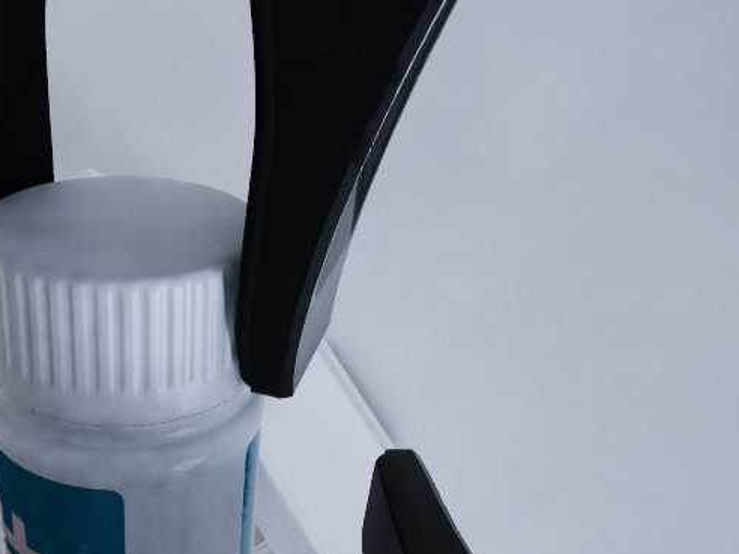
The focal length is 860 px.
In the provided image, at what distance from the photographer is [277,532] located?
0.353 meters

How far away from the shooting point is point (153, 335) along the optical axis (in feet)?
0.290

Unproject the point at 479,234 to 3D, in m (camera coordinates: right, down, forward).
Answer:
(0.071, -0.027, 0.603)

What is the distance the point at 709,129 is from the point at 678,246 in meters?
0.074

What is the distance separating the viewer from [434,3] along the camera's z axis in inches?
2.75

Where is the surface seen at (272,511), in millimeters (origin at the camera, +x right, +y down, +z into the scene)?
(-41, 99, 355)

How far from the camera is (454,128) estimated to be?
2.023ft

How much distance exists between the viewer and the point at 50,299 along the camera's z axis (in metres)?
0.085

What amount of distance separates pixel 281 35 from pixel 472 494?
541 millimetres

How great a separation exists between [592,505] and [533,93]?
272mm

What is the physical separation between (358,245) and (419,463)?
49.9 centimetres

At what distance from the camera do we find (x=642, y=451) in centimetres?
56.5

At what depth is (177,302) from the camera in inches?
3.47

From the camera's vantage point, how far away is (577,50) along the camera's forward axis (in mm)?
605

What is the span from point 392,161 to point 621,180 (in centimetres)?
14.8

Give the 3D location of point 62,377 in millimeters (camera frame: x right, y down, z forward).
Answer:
(-33, 11, 89)

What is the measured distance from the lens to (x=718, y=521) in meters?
0.550
